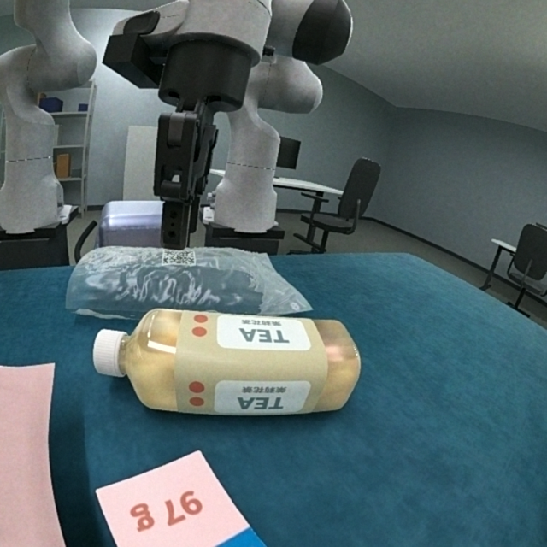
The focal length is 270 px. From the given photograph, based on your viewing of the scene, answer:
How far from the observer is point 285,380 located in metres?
0.160

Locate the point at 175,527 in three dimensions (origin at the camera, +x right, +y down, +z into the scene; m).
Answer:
(-0.037, 0.097, 0.067)

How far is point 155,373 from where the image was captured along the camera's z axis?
0.143m

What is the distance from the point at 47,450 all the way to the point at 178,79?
0.242m

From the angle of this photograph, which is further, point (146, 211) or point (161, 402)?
point (146, 211)

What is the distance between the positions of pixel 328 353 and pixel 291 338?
0.027 meters

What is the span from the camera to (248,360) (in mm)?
157

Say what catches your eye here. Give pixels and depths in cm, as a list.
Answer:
- yellow drink bottle (165,379): 14.5 cm

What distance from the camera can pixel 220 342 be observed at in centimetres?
16.1

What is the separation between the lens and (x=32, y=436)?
74mm

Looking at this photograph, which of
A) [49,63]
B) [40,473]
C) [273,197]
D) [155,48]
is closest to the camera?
[40,473]

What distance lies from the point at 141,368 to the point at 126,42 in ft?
0.755

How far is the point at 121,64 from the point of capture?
0.466 ft

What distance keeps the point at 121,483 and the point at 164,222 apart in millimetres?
174

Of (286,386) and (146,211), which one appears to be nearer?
(286,386)

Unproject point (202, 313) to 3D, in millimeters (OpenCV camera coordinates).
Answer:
(-50, 28, 187)

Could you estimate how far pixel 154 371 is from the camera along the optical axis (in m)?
0.143

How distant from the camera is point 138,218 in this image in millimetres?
513
